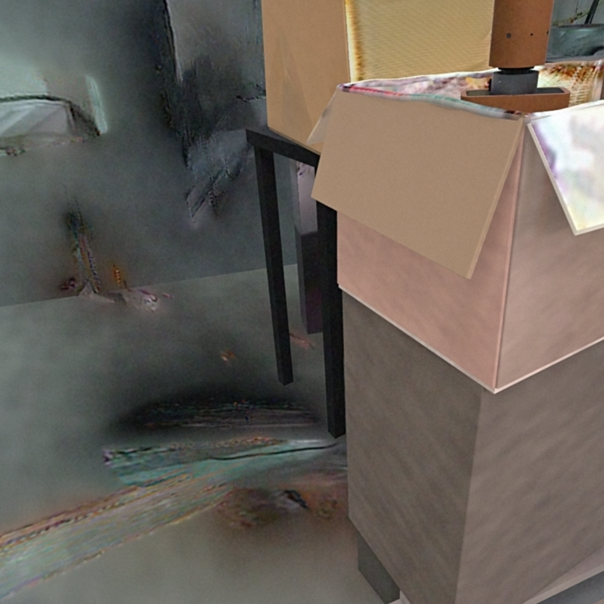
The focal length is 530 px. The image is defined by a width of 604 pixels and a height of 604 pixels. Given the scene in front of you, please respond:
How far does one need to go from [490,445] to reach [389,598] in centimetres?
48.3

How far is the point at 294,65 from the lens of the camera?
2.806 feet

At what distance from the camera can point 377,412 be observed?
685mm

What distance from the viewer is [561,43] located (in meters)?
1.080

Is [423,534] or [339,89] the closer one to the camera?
[339,89]

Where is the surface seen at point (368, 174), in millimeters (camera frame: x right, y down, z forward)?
(63, -121, 503)

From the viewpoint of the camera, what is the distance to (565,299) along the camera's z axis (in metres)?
0.461

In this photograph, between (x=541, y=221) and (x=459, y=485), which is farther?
(x=459, y=485)

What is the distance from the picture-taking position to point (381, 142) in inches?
19.21

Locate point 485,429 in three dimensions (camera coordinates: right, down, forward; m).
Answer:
(0.175, 0.122, 0.509)

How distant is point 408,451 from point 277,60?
0.698 metres

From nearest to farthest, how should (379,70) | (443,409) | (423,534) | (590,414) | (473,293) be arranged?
(473,293) < (443,409) < (590,414) < (423,534) < (379,70)

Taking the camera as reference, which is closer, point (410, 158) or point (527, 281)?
point (527, 281)

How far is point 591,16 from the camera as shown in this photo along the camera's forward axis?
65.72 inches

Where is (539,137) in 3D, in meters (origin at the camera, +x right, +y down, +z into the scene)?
(0.156, -0.108, 0.350)

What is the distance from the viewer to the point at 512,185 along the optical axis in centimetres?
38.2

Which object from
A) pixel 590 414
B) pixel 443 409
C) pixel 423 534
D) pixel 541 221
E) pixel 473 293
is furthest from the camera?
pixel 423 534

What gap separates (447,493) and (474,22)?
62.2 centimetres

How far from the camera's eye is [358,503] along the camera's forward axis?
834 millimetres

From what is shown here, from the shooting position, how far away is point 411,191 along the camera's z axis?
451 mm

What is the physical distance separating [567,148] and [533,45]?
0.369 ft

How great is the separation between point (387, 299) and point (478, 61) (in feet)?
1.421

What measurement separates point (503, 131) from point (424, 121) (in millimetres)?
86
